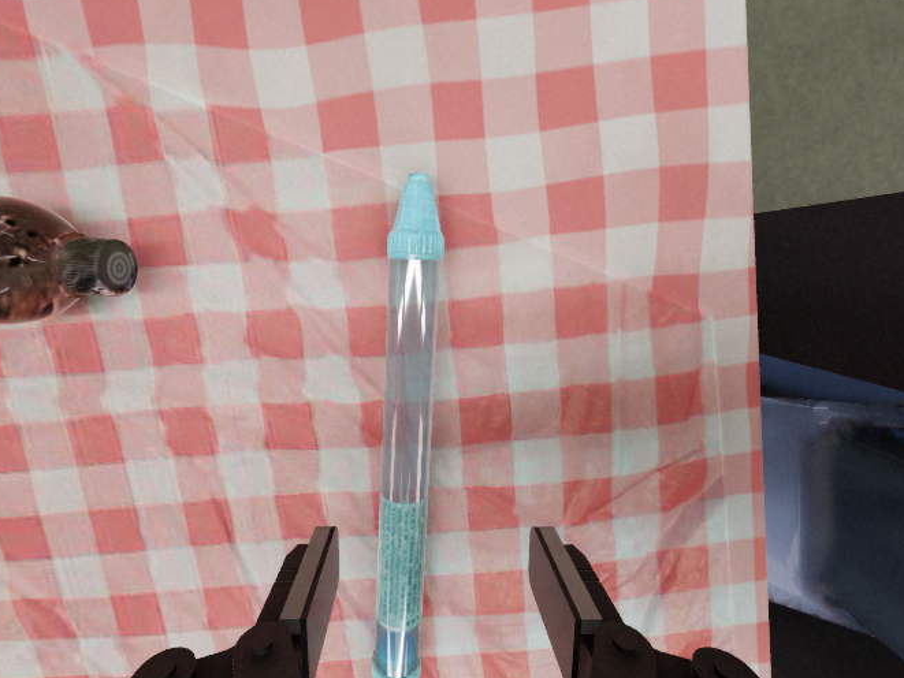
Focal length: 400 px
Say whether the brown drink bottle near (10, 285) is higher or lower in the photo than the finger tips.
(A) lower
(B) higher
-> (B)
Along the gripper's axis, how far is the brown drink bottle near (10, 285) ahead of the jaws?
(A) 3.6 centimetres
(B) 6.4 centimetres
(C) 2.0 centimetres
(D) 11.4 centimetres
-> (B)
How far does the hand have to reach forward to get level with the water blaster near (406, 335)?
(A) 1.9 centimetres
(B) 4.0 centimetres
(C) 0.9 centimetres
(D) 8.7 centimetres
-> (D)
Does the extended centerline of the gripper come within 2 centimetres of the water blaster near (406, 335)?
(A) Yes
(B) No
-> (B)
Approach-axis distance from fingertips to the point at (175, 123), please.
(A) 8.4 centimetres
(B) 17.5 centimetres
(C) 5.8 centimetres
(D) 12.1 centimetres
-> (D)
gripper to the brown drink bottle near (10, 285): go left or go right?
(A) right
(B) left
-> (B)
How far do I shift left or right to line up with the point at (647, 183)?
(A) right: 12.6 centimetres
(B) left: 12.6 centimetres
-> (A)
